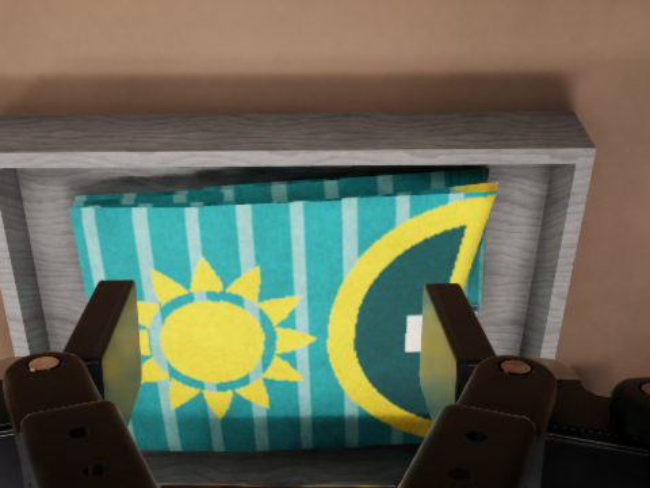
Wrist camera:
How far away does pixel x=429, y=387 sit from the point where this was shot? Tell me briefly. The depth is 6.8 inches.
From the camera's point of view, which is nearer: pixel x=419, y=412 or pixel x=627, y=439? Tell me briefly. Closer: pixel x=627, y=439
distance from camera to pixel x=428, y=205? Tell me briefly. It's 18.1 inches away.
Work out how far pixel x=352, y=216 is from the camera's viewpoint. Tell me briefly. Approximately 18.1 inches.
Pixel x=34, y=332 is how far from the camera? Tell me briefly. Roughly 19.5 inches from the viewpoint.
